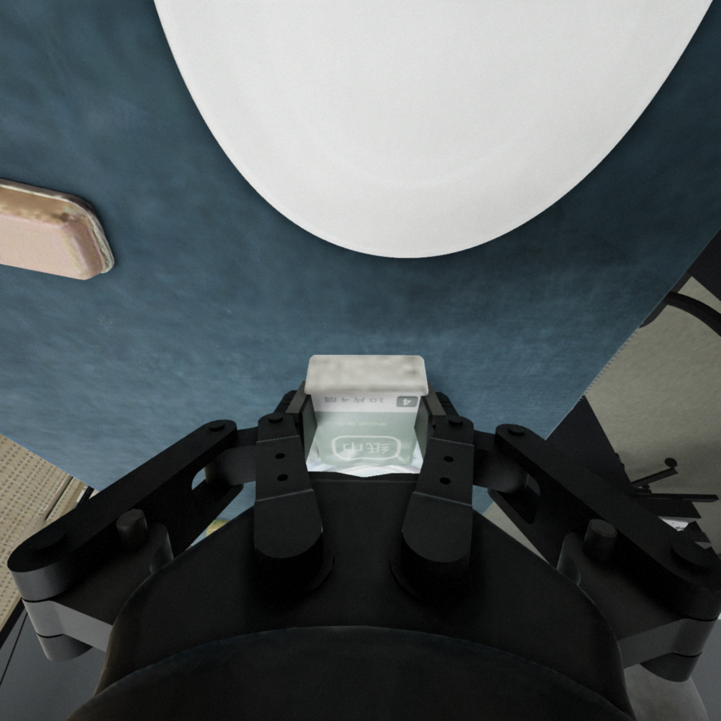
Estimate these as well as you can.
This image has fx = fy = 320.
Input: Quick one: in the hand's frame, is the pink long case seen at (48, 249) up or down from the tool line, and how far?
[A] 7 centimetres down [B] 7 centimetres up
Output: B
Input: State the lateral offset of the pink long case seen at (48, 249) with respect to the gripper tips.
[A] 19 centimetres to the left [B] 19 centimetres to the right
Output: A
